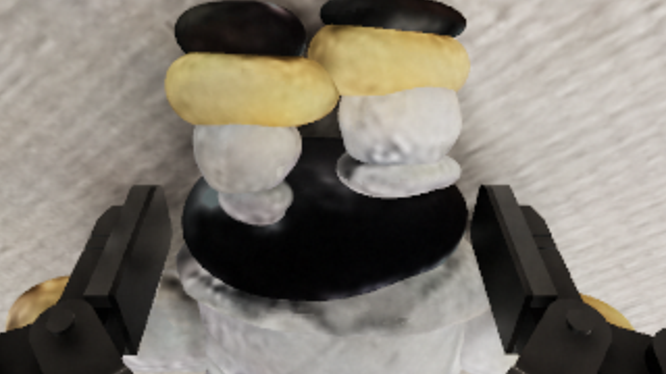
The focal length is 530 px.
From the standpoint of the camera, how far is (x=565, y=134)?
17.2 centimetres

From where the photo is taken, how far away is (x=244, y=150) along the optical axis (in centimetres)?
11.4

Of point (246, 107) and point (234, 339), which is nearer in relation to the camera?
point (246, 107)

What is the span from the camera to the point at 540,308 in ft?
0.380

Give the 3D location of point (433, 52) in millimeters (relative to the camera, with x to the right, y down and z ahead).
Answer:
(23, -30, 115)

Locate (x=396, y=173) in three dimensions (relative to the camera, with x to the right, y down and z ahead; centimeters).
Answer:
(1.4, -0.4, 12.0)

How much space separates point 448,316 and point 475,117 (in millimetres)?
64

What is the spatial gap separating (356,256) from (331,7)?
59 millimetres

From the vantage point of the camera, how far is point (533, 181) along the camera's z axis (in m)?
0.186

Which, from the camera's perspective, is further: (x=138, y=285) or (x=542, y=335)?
(x=138, y=285)

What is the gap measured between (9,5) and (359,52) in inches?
3.90

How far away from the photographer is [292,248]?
5.05 inches

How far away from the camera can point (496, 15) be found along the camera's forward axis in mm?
144

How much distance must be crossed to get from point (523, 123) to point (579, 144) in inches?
0.86

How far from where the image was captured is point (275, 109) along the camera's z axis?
0.112 metres

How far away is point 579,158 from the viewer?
0.179m

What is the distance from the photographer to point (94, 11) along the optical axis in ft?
0.457

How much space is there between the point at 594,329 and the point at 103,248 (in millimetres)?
108

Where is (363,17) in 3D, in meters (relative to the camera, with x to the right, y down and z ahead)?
(0.007, -0.038, 0.114)

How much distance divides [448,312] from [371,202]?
0.034 meters
